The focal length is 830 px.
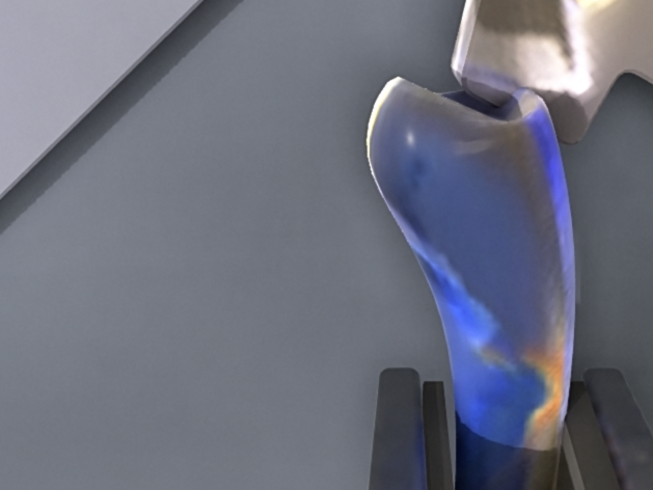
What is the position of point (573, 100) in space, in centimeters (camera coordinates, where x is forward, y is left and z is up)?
(7.0, -2.1, 1.2)

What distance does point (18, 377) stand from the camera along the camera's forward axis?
0.110m

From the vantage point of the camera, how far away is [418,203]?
6.6 centimetres

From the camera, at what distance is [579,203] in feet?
0.333

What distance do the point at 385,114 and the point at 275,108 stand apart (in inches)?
1.24

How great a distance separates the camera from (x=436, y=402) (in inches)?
3.33

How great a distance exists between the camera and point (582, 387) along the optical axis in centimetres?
8.5

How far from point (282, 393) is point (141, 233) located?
0.029 m

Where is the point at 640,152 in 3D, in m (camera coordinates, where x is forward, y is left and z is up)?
(0.099, -0.038, 0.011)

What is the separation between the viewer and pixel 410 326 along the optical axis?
109 mm

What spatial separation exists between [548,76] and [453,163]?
0.043 ft

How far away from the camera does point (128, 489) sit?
0.120 meters

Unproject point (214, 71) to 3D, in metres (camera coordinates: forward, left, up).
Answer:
(0.091, 0.012, 0.019)

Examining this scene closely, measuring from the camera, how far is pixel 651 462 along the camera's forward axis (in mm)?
75

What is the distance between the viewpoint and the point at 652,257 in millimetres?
106
